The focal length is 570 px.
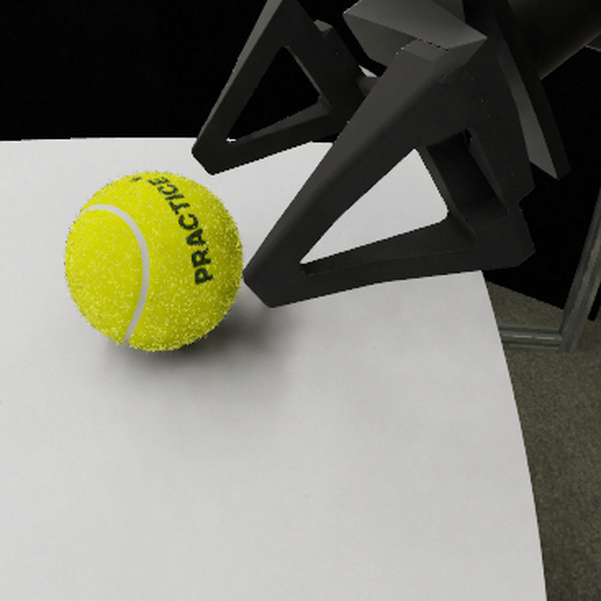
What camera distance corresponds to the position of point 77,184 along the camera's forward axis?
1.105 ft

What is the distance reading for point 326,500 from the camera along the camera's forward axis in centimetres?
16.3

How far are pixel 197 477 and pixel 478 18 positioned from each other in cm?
15.5

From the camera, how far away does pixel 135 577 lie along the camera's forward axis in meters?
0.137

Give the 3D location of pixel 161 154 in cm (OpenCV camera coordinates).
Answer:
(-9.4, -10.1, 37.6)

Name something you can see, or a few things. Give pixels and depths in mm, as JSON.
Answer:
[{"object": "yellow tennis ball", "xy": [166, 253], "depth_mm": 174}]

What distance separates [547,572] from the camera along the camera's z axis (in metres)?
0.814

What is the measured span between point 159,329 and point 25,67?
4.197 ft

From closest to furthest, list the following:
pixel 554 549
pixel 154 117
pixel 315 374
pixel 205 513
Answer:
pixel 205 513 < pixel 315 374 < pixel 554 549 < pixel 154 117

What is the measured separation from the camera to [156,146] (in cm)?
38.9

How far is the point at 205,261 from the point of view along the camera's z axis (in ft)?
0.596

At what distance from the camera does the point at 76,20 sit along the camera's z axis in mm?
1091

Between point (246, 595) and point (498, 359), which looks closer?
point (246, 595)

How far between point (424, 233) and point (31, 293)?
177 mm

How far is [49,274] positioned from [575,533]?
0.967m

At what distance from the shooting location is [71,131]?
1.255 meters

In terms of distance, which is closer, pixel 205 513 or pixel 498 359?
pixel 205 513

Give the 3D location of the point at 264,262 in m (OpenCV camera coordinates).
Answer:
(-0.010, -0.010, 0.151)
